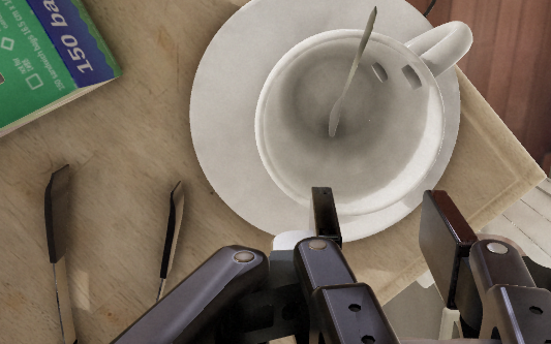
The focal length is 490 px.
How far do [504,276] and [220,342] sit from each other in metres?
0.069

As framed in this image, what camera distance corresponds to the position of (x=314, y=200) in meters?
0.151

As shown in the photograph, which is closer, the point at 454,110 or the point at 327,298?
the point at 327,298

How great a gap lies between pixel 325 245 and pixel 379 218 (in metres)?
0.239

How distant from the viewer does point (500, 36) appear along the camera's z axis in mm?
1199

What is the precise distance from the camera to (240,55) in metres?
0.329

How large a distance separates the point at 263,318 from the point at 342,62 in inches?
9.47

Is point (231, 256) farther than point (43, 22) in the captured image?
No

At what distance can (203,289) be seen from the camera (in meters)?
0.105

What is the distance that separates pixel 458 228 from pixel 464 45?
0.145m

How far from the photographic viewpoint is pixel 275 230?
354 mm

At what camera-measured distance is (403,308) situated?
672mm

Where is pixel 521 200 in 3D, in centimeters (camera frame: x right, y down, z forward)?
(43.4, 5.1, 85.3)

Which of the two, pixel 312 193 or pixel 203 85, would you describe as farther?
pixel 203 85

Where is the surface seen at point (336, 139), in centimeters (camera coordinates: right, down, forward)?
(4.3, -2.2, 34.2)

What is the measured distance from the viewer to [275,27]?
32.4 cm

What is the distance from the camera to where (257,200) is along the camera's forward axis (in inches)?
13.99
